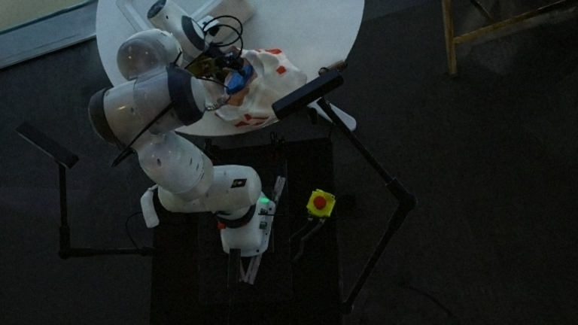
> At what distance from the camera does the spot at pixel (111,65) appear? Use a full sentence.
The depth at the spot at pixel (111,65) is 177 centimeters.
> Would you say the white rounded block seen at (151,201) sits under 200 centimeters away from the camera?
Yes.
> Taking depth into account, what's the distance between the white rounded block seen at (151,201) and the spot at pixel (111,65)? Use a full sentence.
The distance of the white rounded block seen at (151,201) from the spot at pixel (111,65) is about 67 centimeters.
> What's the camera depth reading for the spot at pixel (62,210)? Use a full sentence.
The spot at pixel (62,210) lies at roughly 126 centimeters from the camera.
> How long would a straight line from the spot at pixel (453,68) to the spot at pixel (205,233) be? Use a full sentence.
The vector from the spot at pixel (453,68) to the spot at pixel (205,233) has a length of 141 centimeters.
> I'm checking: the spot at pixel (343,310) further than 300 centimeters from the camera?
No.
